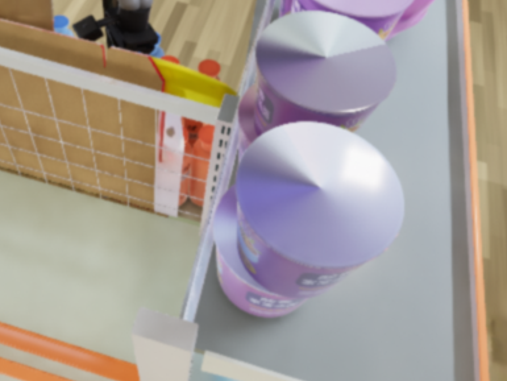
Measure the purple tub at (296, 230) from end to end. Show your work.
Actual size ≈ 14.9 cm
Edge pixels: (318, 122), (322, 293)
Size in the image = √((322 - 318)² + (293 - 122)²) = 171 px
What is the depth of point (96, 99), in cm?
89.9
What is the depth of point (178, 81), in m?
0.831
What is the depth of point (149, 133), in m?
0.923
